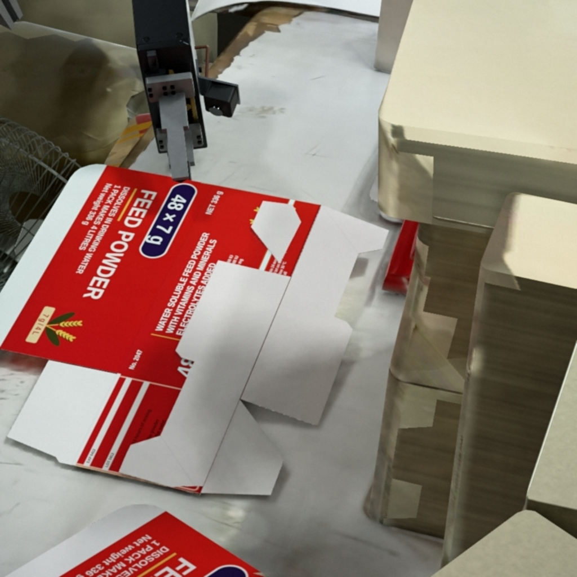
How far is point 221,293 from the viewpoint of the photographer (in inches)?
50.39

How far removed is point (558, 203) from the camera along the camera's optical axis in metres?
0.925

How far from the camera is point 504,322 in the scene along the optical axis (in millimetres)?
887

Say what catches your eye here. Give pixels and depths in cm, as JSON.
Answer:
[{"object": "grey electric fan", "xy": [29, 230], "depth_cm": 189.8}, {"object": "red flat box", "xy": [155, 275], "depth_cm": 129.9}]

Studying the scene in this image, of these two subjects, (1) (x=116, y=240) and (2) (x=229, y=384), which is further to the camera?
(1) (x=116, y=240)

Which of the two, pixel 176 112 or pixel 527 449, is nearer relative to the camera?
pixel 527 449

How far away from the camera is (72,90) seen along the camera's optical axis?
2577mm

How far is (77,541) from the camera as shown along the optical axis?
3.308ft

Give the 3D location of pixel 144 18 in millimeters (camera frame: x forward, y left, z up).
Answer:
(1350, 116, 217)

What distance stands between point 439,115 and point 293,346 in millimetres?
329

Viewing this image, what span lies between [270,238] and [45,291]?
0.183m

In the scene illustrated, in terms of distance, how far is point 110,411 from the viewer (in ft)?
3.906

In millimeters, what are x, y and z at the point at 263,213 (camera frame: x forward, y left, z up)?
(1353, 20, 60)

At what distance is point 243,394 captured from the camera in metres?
1.205

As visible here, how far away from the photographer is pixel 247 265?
1309 mm

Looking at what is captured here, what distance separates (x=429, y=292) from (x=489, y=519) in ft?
0.450

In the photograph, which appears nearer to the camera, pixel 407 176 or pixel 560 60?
pixel 407 176

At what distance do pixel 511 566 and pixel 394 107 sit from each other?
16.11 inches
